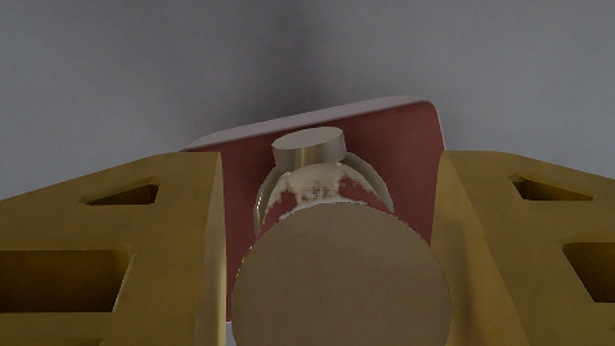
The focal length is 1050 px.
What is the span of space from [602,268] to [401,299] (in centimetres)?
1.3

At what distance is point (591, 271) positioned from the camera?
0.212 feet

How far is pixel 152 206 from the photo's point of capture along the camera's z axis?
0.068 metres

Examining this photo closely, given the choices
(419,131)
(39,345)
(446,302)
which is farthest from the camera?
(419,131)

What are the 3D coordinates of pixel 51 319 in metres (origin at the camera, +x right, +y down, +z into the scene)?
(-0.013, 0.007, 0.052)

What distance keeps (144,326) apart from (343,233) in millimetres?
21

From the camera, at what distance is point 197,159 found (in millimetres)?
78

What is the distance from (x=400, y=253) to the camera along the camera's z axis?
7.0cm

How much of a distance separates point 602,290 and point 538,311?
1.5 cm

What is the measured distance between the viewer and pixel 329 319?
2.76 inches

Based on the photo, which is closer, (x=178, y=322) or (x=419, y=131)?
(x=178, y=322)

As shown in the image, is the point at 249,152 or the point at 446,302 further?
the point at 249,152

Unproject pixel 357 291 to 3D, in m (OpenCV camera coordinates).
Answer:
(0.003, 0.008, 0.070)

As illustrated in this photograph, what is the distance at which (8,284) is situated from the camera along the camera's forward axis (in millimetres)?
64

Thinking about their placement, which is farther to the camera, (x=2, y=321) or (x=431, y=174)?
(x=431, y=174)

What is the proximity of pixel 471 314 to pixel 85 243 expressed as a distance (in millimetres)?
25

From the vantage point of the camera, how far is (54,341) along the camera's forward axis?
0.050 meters

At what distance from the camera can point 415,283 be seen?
0.070 meters

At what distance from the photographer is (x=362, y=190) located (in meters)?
0.090

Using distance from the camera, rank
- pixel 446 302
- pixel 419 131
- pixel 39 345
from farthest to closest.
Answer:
1. pixel 419 131
2. pixel 446 302
3. pixel 39 345

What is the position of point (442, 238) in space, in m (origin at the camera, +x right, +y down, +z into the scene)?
(0.011, 0.005, 0.083)
